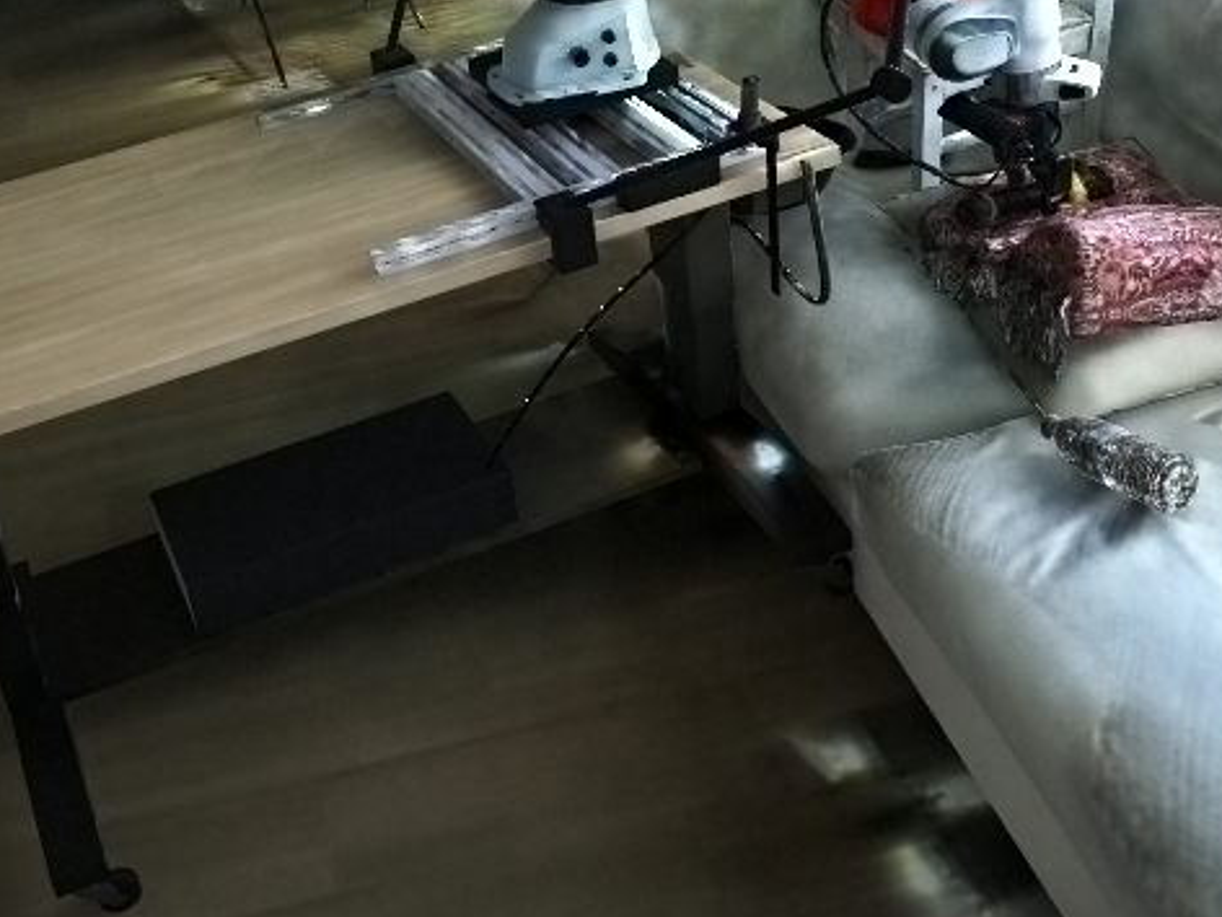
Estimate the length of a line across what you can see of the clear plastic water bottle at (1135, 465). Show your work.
Real size ≈ 17.8 cm
Edges: (1051, 425), (1195, 494)
Size in the image = √((1195 − 1051)² + (494 − 425)²) = 160 px
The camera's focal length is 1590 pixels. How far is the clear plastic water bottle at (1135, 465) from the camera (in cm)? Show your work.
Distance from the camera = focal length × real size ÷ size in the image = 1590 × 17.8 ÷ 160 = 176.9 cm
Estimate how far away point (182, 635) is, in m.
2.166
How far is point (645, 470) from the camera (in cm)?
232.7
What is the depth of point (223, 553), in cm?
216.5
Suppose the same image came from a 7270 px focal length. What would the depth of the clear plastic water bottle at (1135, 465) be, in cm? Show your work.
Distance from the camera = focal length × real size ÷ size in the image = 7270 × 17.8 ÷ 160 = 808.8 cm
